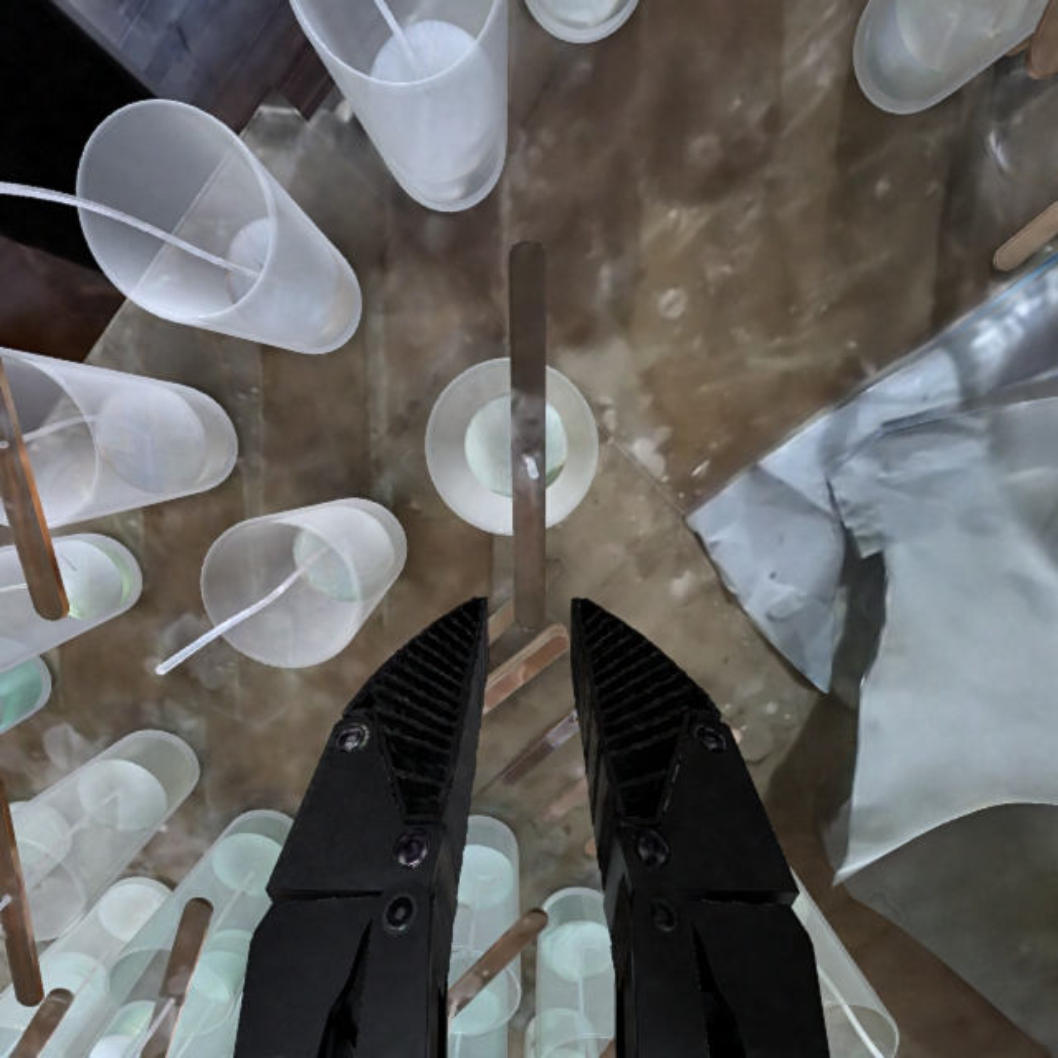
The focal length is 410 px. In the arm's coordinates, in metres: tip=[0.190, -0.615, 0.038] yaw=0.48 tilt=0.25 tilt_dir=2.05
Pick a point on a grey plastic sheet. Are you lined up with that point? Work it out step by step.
Grey plastic sheet: pixel (786, 551)
Going straight down, the gripper lands at: (529, 608)
Error right in the image ≈ 0.128 m
Error up in the image ≈ 0.002 m
Image right, in the arm's axes = (cos(yaw), sin(yaw)) = (cos(0.48), sin(0.48)) = (0.887, 0.462)
Image up, in the arm's axes = (-sin(yaw), cos(yaw)) = (-0.462, 0.887)
Move = error right × image right + error up × image up = 0.128 × (0.887, 0.462) + 0.002 × (-0.462, 0.887) = (0.113, 0.061) m
Target = tip + move = (0.190, -0.615) + (0.113, 0.061) = (0.303, -0.554) m
Distance to move = √(0.113² + 0.061²) = 0.128 m
Lined up (within 0.02 m)? 0.128 ≥ 0.02, so no
